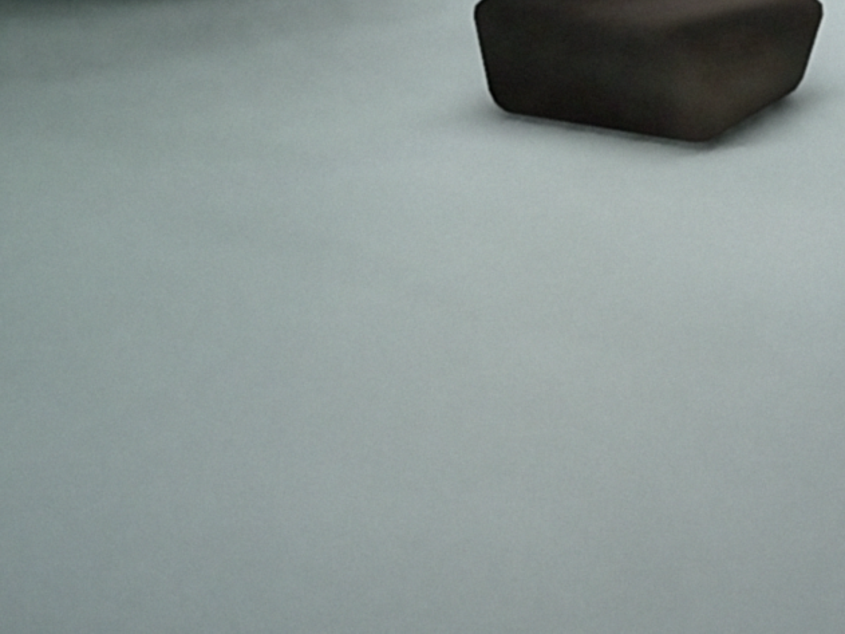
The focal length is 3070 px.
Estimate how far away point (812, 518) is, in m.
0.495
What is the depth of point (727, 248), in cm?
60.4
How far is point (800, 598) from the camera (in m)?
0.470
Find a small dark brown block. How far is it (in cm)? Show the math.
Pixel: (642, 24)
Endpoints: (475, 27), (803, 75)
Size in pixels = sqrt((803 - 475)**2 + (75 - 27)**2) = 331 px
True size ~ 7.3 cm
Distance = focal length * true size / size in pixels = 3070 * 7.3 / 331 = 67.7 cm
